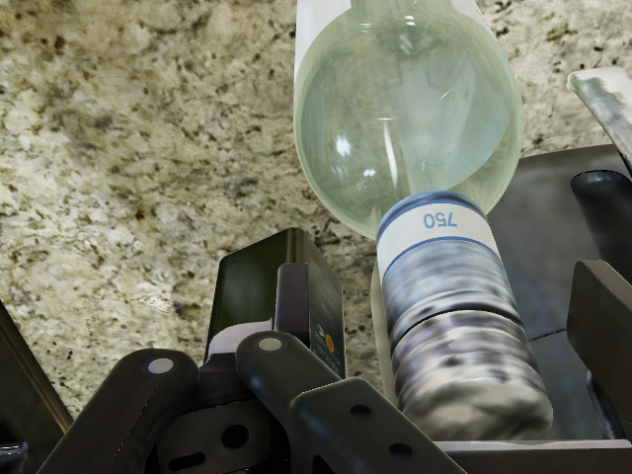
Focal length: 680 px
Operator: how far away is the clear bottle at 373,69 from the camera in this shot
Robot: ~191 mm
Operator: how far away is pixel 311,317 from the camera in this shot
Robot: ~424 mm
Operator: how far away is pixel 629,266 from the camera in this shot
Robot: ~342 mm
